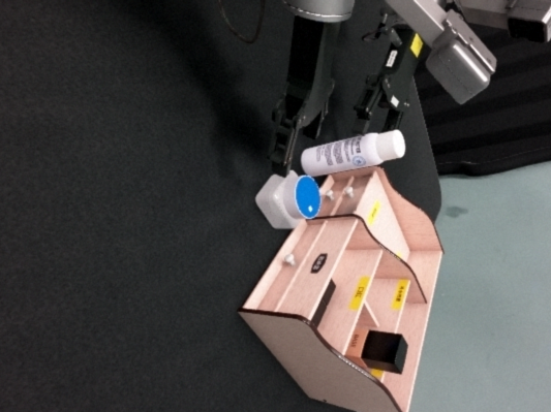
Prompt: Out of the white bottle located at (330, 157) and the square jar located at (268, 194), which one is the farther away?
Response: The white bottle.

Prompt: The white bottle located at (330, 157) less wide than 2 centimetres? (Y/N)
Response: N.

